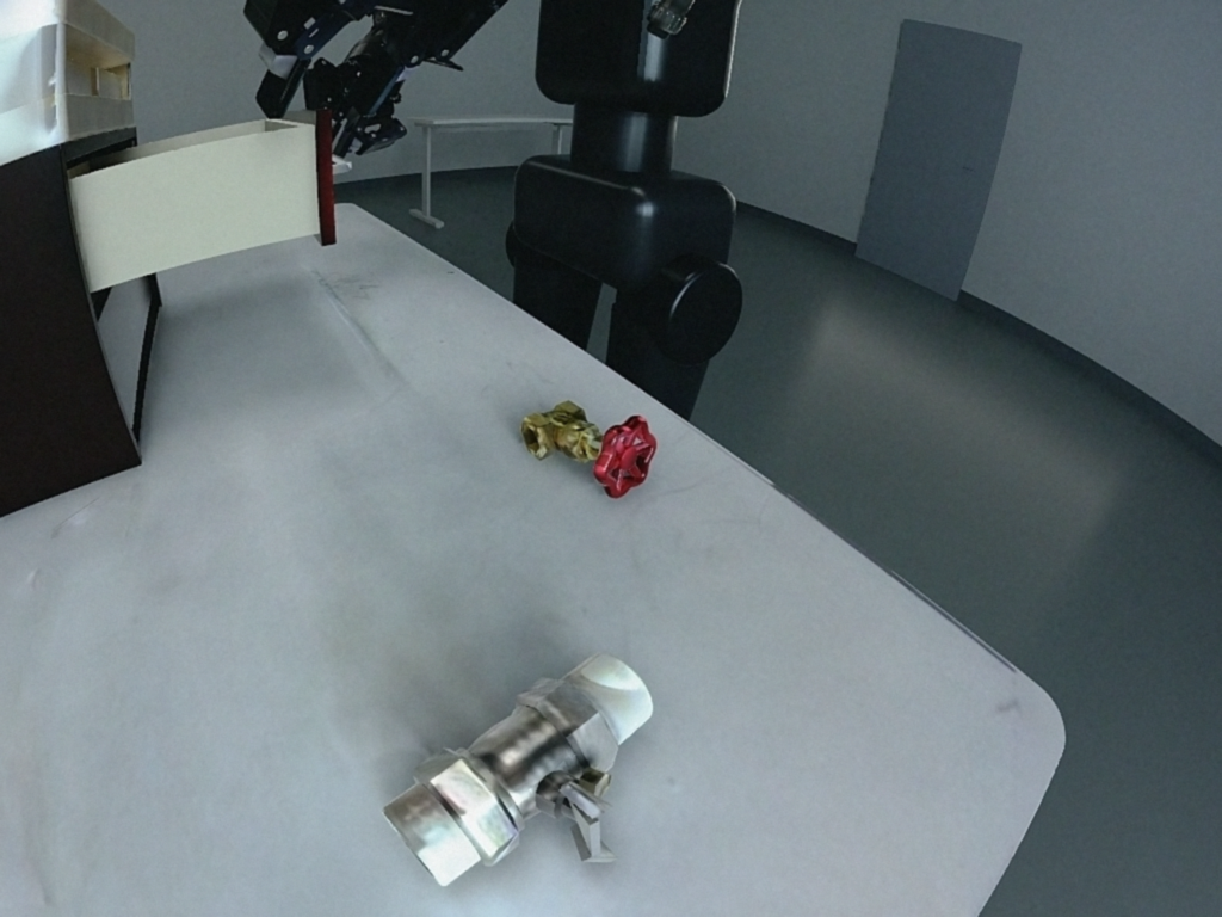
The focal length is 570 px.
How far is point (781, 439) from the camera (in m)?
1.798
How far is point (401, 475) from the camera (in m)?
0.320
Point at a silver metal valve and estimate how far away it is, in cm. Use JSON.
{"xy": [467, 801], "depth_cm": 14.4}
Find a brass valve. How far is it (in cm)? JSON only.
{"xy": [569, 441], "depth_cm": 32.7}
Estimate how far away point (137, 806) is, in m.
0.139
